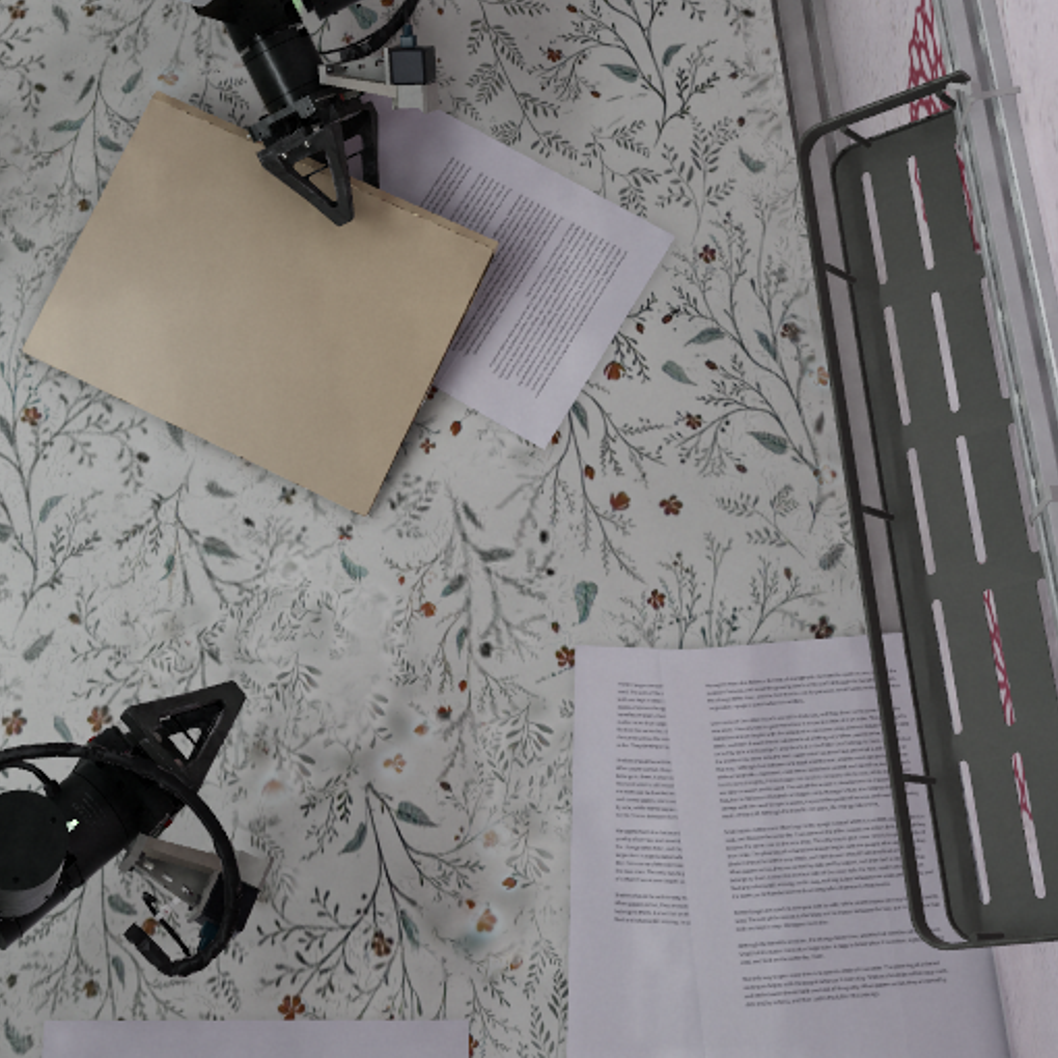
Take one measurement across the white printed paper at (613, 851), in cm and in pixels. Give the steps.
Actual span ~ 8.0 cm
Edge pixels: (570, 851), (681, 851)
Span in the image = 681 - 570 = 111 px
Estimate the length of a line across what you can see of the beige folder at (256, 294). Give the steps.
Actual span ~ 31.1 cm
Edge pixels: (91, 215), (433, 380)
Span in the image = sqrt((433 - 91)**2 + (380 - 215)**2) = 380 px
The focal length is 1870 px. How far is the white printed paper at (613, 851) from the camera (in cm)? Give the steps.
Distance from the camera = focal length * actual span / span in the image = 1870 * 8.0 / 111 = 134.8 cm
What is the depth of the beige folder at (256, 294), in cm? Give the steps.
Distance from the camera = focal length * actual span / span in the image = 1870 * 31.1 / 380 = 153.0 cm
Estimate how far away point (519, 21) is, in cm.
160.1
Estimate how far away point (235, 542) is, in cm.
143.4
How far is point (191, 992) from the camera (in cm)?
131.2
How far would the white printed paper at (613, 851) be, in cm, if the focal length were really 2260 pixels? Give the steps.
Distance from the camera = focal length * actual span / span in the image = 2260 * 8.0 / 111 = 162.9 cm
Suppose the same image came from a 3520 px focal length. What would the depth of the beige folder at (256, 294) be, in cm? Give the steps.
Distance from the camera = focal length * actual span / span in the image = 3520 * 31.1 / 380 = 288.1 cm
